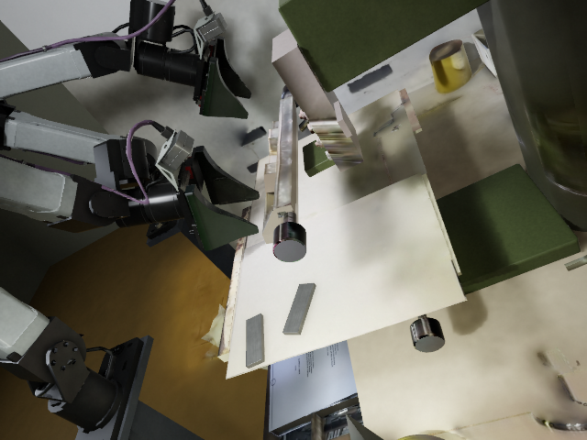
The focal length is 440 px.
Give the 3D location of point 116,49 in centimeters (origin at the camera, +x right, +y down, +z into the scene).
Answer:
(-29.5, -28.3, 73.8)

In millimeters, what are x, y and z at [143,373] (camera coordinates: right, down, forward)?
(-210, 215, 622)

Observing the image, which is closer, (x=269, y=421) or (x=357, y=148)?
(x=357, y=148)

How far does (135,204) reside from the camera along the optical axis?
64.4 centimetres

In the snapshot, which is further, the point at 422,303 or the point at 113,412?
the point at 113,412

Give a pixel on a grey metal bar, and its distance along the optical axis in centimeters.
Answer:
(254,326), 56.2 centimeters

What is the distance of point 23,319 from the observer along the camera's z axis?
502mm

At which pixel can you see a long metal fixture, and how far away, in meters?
[291, 245], 0.408 meters

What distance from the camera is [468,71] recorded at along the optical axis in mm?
893

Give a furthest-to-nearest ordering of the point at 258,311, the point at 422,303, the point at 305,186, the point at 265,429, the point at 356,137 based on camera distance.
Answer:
the point at 265,429
the point at 305,186
the point at 258,311
the point at 356,137
the point at 422,303

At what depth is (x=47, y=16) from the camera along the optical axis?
909mm

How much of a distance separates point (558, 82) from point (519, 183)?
22.5 cm

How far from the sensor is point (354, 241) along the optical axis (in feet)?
1.902

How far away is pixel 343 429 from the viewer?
31.58 inches

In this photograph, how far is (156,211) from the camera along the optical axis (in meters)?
0.646

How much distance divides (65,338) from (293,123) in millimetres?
389

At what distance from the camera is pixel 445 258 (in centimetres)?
48.4

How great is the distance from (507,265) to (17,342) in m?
0.576

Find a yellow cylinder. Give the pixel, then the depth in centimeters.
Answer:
(443, 58), 86.8 centimeters

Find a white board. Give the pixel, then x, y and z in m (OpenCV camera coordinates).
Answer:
[369, 253], at (0.094, 0.042, 0.551)

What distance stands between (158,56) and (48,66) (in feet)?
0.587
